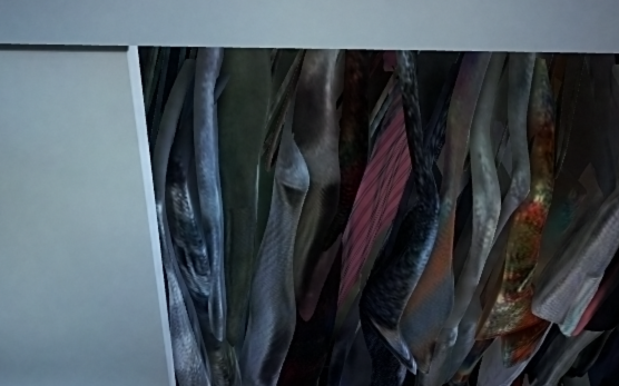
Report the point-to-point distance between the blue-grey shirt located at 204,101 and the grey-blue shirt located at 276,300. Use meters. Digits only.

0.33

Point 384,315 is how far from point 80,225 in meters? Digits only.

0.62

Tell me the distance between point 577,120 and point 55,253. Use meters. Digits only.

0.81

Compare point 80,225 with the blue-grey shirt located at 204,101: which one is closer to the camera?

point 80,225

